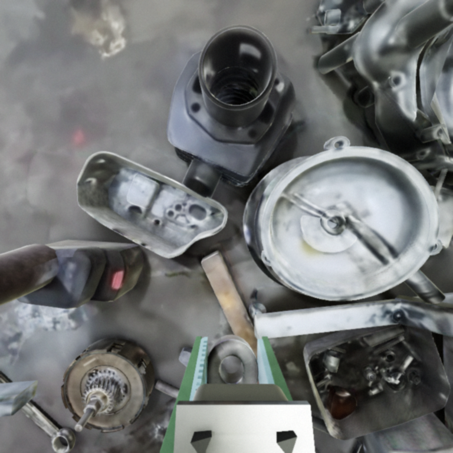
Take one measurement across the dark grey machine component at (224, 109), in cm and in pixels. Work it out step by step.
Physical size ≈ 13.1 cm
Edge pixels: (177, 80), (277, 143)
Size in the image = sqrt((277 - 177)^2 + (143 - 80)^2) = 118 px
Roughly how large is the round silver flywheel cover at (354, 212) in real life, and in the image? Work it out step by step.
Physical size ≈ 14.6 cm
Edge pixels: (352, 300), (356, 146)
Size in the image = sqrt((356 - 352)^2 + (300 - 146)^2) = 154 px
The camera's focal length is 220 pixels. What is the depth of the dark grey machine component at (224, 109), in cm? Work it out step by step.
Distance = focal length * physical size / size in the image = 220 * 13.1 / 118 = 24.4 cm
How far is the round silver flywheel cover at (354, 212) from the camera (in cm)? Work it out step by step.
Distance = focal length * physical size / size in the image = 220 * 14.6 / 154 = 20.9 cm
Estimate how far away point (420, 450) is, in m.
0.281
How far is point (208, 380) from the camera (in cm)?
13.5
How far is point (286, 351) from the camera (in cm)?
34.7
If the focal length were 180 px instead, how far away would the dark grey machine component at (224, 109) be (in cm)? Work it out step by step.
Distance = focal length * physical size / size in the image = 180 * 13.1 / 118 = 20.0 cm
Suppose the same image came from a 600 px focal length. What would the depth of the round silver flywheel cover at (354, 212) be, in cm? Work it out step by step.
Distance = focal length * physical size / size in the image = 600 * 14.6 / 154 = 56.9 cm
